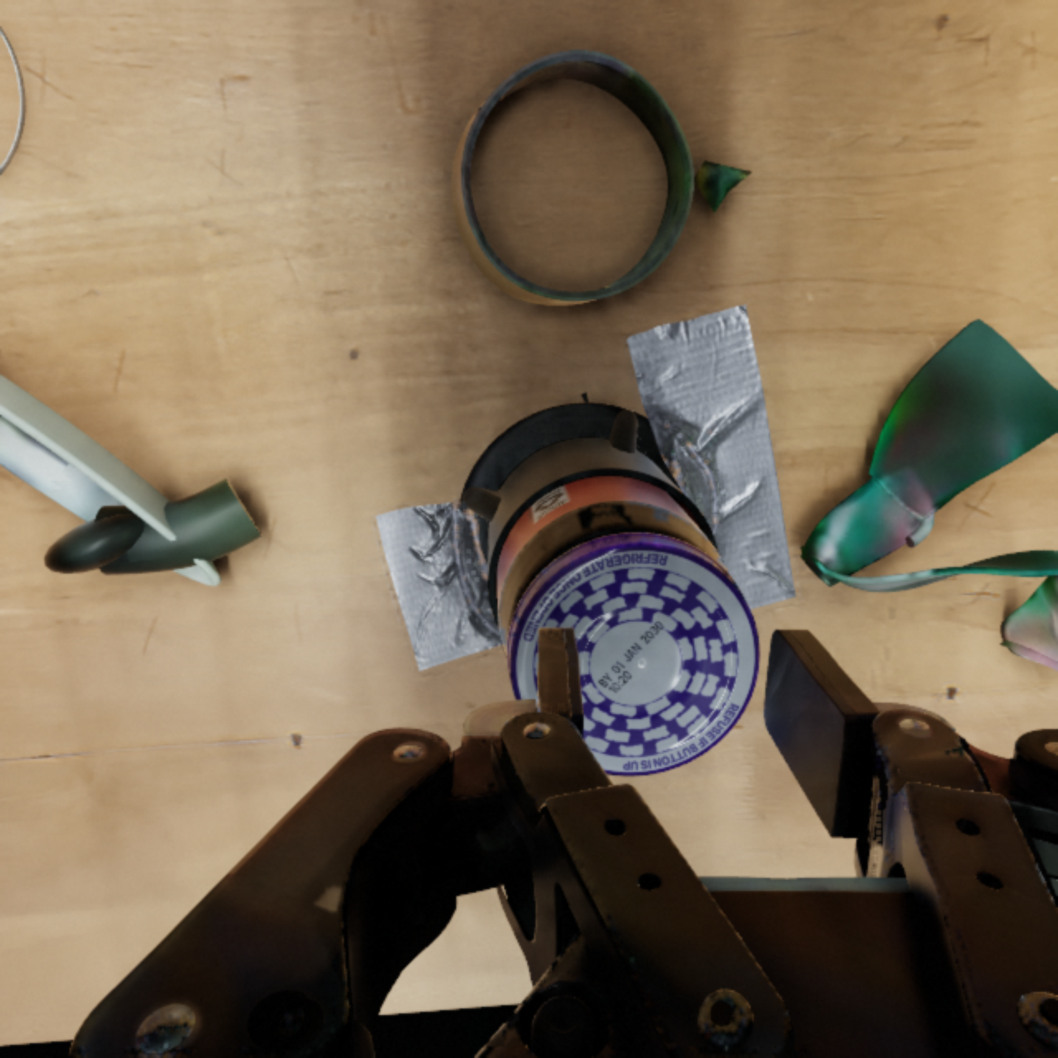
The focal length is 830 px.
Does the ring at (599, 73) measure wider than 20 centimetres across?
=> No.
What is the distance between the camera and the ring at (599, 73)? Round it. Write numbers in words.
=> Twenty-nine centimetres.
